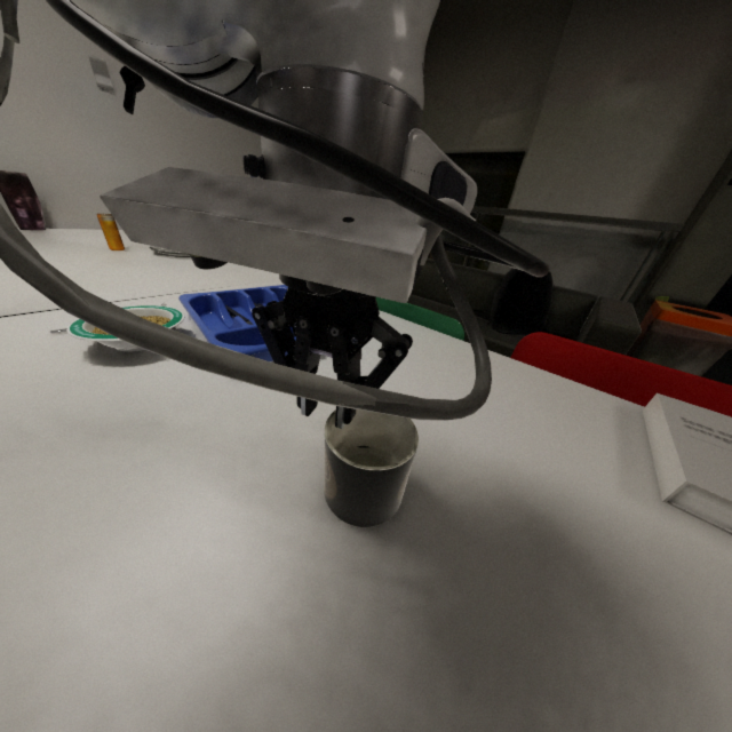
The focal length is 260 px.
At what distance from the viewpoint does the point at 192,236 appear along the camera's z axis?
100 mm

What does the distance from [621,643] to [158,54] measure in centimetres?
47.3

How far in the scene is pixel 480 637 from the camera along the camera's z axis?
19.7cm

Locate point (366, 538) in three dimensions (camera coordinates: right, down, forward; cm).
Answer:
(0.1, 16.4, 24.9)

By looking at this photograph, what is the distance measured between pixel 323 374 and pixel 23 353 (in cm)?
50.5

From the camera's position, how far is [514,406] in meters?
0.45

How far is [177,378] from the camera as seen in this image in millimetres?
428

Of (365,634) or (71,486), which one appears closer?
(365,634)

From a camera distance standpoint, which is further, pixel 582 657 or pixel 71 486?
pixel 71 486

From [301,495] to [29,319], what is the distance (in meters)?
0.73

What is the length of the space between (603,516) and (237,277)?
1.13 m

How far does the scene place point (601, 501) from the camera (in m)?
0.31

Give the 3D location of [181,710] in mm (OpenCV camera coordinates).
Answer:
(-111, 207, 157)

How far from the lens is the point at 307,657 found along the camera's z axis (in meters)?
0.18

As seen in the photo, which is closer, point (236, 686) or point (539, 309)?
point (236, 686)

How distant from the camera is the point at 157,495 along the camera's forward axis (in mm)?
263

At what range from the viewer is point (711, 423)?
15.60 inches

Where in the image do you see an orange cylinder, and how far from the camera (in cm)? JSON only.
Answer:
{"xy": [112, 240], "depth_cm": 112.0}
